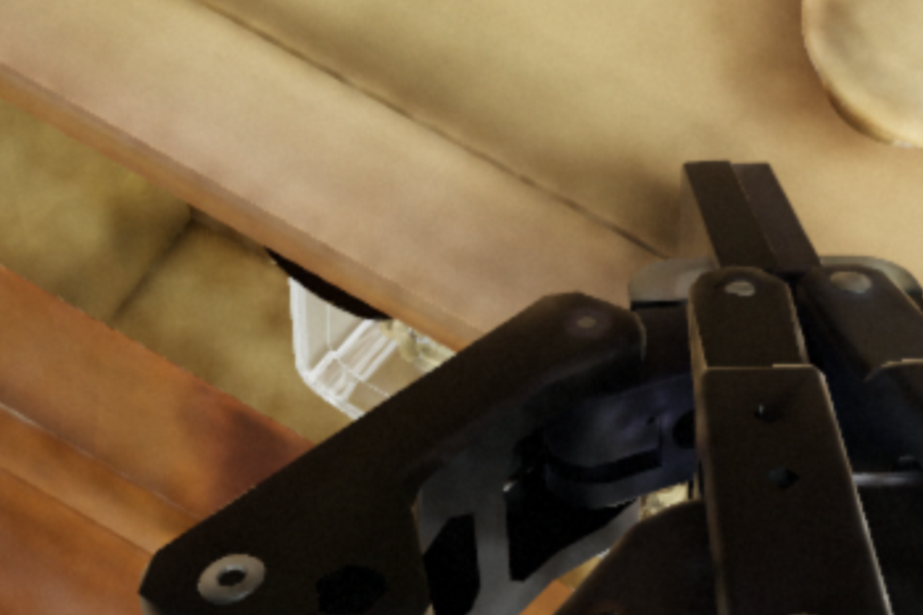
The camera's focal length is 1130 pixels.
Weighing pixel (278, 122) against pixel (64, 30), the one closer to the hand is pixel (278, 122).
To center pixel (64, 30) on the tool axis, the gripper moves 0.102 m left and 0.025 m up.
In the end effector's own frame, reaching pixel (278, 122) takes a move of 0.069 m left, 0.012 m up and 0.015 m forward.
